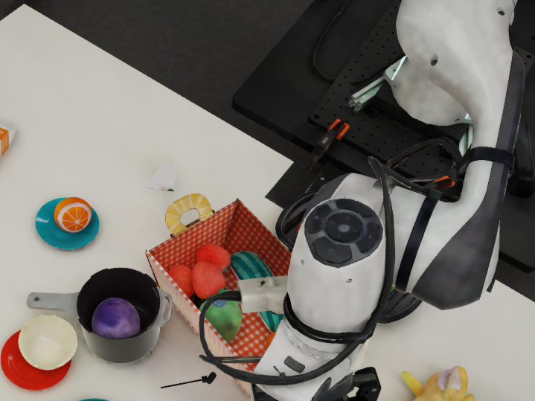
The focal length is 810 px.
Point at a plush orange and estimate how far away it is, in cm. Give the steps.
Pixel: (69, 211)
Endpoints: (54, 215), (91, 215)
Size in the image = 91 - 54 = 37 px
True size ≈ 5.7 cm
Distance from the camera = focal length × true size / size in the image = 810 × 5.7 / 37 = 124.8 cm
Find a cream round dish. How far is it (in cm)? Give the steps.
Pixel: (47, 345)
Endpoints: (18, 342), (77, 342)
Size in the image = 77 - 18 = 59 px
True size ≈ 7.9 cm
Distance from the camera = focal length × true size / size in the image = 810 × 7.9 / 59 = 108.5 cm
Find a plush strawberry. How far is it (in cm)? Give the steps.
Pixel: (207, 278)
Endpoints: (193, 286), (220, 272)
Size in the image = √((220 - 193)² + (286 - 272)²) = 30 px
True size ≈ 4.5 cm
Distance from the camera = focal length × true size / size in the image = 810 × 4.5 / 30 = 121.5 cm
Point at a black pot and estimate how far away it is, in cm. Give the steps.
Pixel: (109, 280)
Endpoints: (83, 331), (128, 267)
Size in the image = √((128 - 83)² + (331 - 267)²) = 78 px
True size ≈ 11.0 cm
Distance from the camera = focal length × true size / size in the image = 810 × 11.0 / 78 = 114.2 cm
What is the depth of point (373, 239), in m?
0.70
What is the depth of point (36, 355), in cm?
111.3
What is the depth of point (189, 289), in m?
1.18
